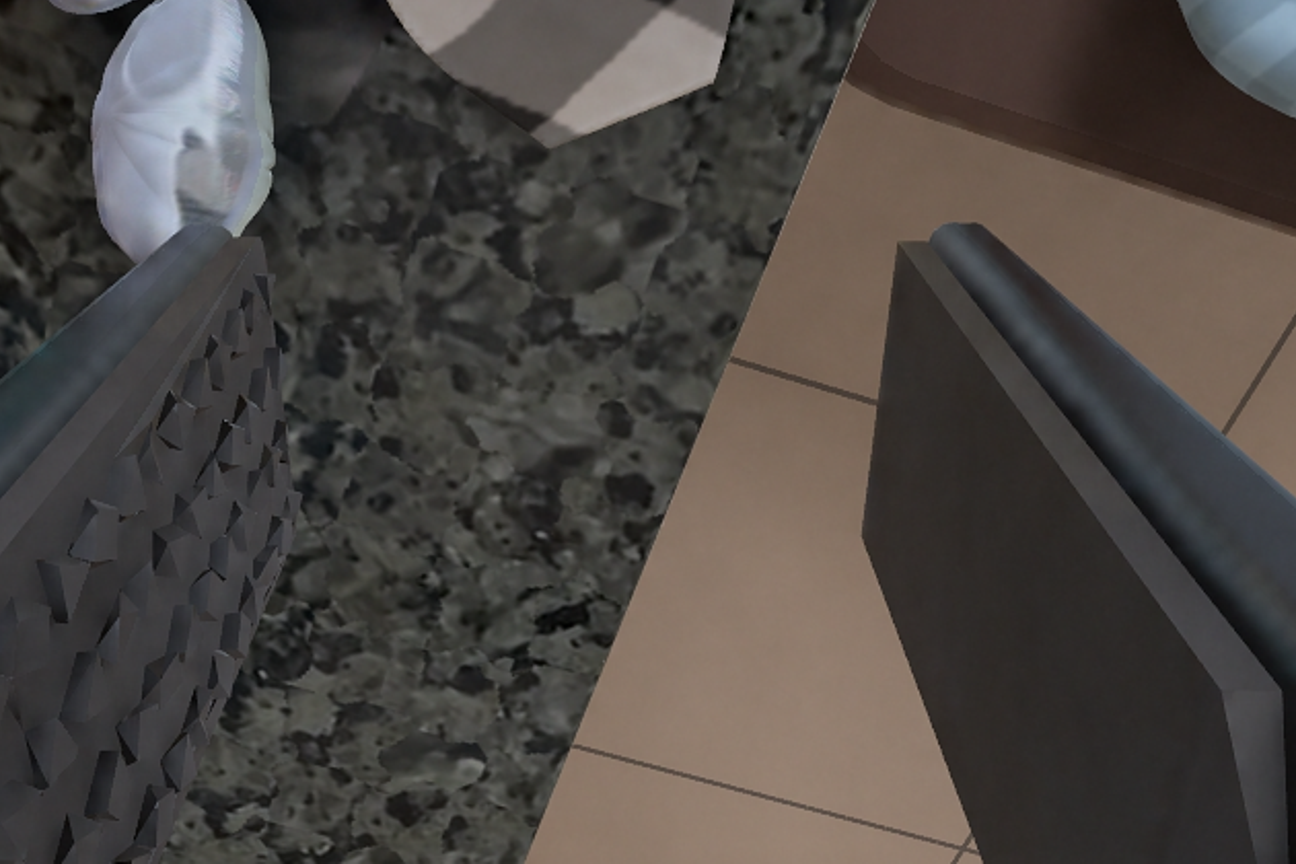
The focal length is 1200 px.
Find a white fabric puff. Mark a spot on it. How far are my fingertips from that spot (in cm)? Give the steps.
Where the fingertips would meet: pixel (578, 391), depth ≈ 9.0 cm
White fabric puff: pixel (165, 163), depth ≈ 16.2 cm
Ahead = object depth − fingertip depth = 16.2 − 9.0 = 7.2 cm
Right of the fingertips ≈ -5.4 cm
Down from the fingertips ≈ -3.3 cm
Total distance = √(ahead² + right² + down²) = √(7.2² + (-5.4)² + (-3.3)²) = 9.6 cm
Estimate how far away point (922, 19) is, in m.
0.457
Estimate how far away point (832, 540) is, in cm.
110.4
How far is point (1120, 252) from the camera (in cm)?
97.4
